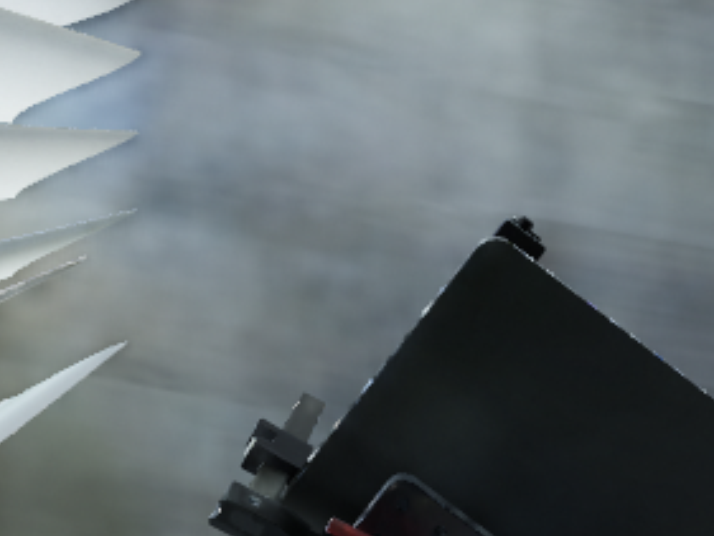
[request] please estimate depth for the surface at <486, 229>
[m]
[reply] 1.32 m
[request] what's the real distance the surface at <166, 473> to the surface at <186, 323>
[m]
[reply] 0.21 m
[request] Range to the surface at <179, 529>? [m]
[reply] 1.41 m
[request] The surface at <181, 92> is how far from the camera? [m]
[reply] 1.34 m
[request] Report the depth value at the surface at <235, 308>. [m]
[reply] 1.37 m
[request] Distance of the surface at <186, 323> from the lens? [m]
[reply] 1.38 m
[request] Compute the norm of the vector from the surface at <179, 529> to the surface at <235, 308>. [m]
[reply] 0.32 m
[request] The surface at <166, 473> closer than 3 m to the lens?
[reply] yes
